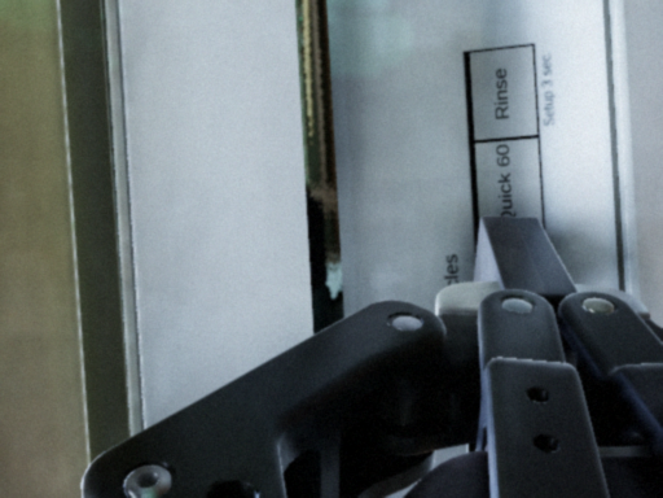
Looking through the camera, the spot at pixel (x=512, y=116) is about 17.3 centimeters away.
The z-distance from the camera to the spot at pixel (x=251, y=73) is 14.7 centimeters.
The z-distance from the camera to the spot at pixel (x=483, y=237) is 16.0 centimeters.
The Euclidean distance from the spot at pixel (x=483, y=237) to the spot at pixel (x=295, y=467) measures 7.0 centimeters.
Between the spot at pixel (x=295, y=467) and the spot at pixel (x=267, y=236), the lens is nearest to the spot at pixel (x=295, y=467).
